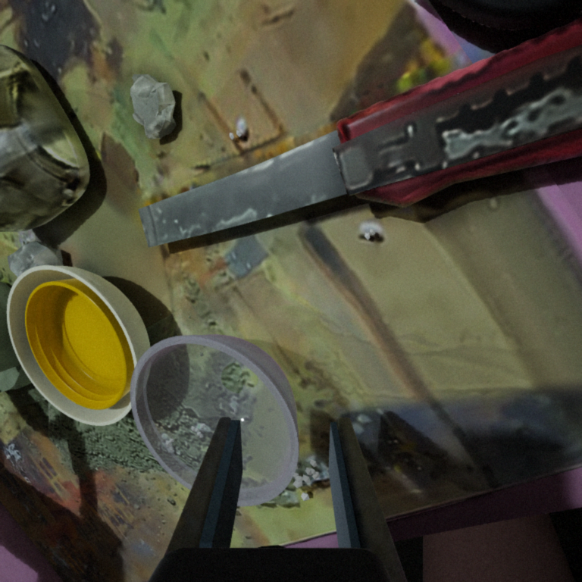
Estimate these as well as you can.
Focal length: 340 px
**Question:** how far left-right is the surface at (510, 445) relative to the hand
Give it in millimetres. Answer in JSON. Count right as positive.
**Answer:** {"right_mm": 85}

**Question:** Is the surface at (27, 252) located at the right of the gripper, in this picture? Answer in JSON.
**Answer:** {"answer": false}

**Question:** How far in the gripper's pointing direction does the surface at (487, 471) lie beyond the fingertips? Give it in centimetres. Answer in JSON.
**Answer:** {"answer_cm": 1.3}

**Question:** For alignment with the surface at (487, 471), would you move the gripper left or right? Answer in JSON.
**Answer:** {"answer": "right"}

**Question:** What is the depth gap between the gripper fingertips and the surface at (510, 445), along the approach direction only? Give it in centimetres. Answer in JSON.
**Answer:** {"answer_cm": 1.1}

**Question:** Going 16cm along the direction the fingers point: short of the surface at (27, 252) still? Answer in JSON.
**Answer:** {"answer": false}

